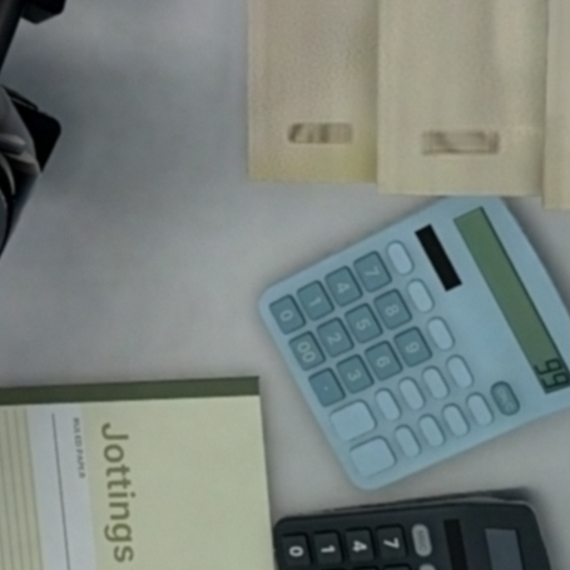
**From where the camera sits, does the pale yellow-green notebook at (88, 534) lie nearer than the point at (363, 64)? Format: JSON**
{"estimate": false}

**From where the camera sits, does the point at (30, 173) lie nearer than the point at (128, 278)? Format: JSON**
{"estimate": true}

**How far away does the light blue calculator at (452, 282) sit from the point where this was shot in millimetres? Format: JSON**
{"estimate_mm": 664}

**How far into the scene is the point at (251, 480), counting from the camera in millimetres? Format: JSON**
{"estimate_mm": 717}

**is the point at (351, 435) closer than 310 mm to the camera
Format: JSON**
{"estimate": false}

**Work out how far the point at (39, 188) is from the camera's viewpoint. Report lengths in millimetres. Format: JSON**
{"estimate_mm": 719}

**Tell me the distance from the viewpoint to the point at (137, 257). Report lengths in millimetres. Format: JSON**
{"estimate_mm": 716}

